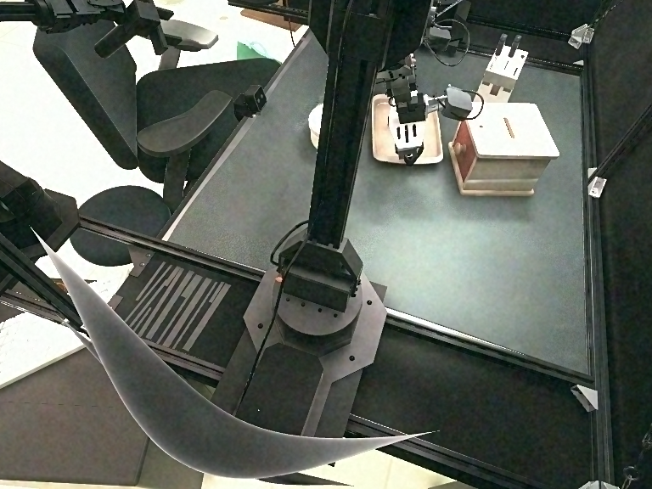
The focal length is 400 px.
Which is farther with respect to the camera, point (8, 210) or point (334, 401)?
point (8, 210)

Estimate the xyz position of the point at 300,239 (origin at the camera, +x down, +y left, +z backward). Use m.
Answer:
(-0.005, 0.029, -0.463)

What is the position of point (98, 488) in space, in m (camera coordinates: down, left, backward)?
(0.538, 0.503, -0.883)

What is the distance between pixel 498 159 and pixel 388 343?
1.292 ft

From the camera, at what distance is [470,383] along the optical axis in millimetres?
598

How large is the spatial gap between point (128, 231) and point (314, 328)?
0.41 meters

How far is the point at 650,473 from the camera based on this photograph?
46.5cm

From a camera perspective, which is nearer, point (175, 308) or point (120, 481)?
point (175, 308)

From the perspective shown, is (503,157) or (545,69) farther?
(545,69)

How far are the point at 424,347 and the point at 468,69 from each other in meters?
0.79

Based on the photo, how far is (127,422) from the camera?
0.79 metres

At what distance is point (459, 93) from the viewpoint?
69.8 cm

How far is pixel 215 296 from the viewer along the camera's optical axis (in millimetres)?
666

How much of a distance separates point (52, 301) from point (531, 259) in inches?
29.76

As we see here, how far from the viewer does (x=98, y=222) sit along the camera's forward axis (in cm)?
72.1

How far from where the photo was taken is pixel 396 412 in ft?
1.88

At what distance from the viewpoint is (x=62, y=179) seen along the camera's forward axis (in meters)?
1.81

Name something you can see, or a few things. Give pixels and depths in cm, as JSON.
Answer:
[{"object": "wooden box", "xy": [511, 167], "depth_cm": 75.0}]
